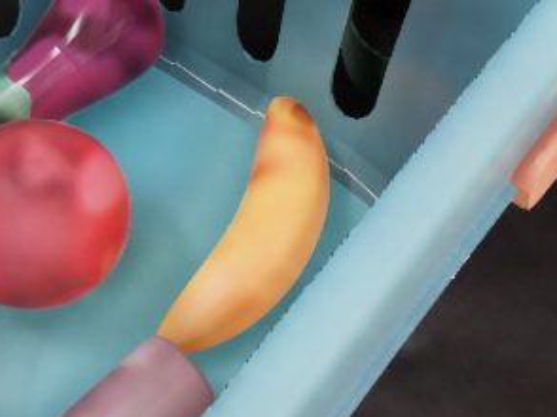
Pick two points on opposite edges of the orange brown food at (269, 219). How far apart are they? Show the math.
True size ≈ 6.3 cm
Endpoints: (206, 348), (316, 127)
Apparent size = √((316 - 206)² + (348 - 127)²) = 247 px
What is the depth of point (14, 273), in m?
0.23
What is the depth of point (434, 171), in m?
0.13
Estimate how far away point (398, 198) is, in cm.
12.5
